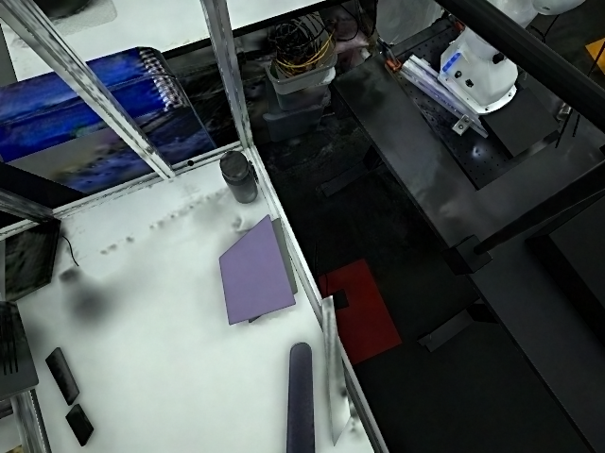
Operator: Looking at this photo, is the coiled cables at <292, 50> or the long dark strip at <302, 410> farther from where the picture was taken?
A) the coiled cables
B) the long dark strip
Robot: A
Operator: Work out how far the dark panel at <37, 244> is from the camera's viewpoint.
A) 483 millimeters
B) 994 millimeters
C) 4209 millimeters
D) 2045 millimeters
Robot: B
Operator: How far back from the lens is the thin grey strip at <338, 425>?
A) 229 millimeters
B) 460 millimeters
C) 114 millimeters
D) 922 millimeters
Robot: D
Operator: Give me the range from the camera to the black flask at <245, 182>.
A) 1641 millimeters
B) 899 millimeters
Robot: B
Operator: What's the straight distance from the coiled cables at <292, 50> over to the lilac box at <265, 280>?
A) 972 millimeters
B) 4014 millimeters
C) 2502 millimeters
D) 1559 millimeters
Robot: A
